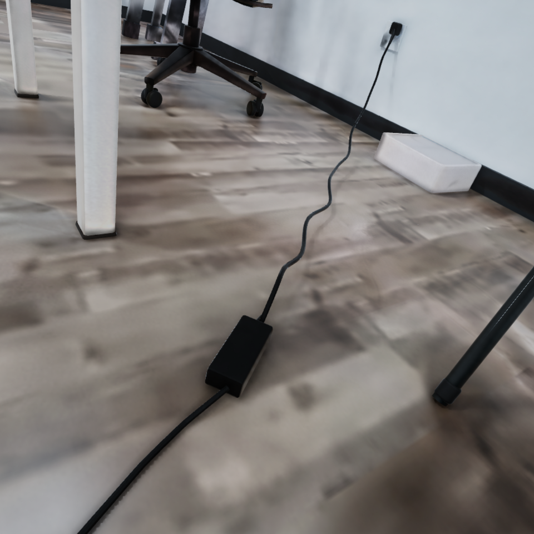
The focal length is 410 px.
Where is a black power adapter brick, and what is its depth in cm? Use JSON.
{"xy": [238, 349], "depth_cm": 50.4}
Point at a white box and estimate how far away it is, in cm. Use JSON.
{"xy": [410, 162], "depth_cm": 127.1}
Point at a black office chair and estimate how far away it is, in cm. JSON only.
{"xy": [193, 57], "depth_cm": 149.9}
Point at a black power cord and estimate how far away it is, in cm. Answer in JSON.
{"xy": [396, 30], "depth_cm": 145.2}
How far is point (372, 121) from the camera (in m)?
1.625
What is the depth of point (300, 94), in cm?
193.1
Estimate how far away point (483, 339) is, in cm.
52.4
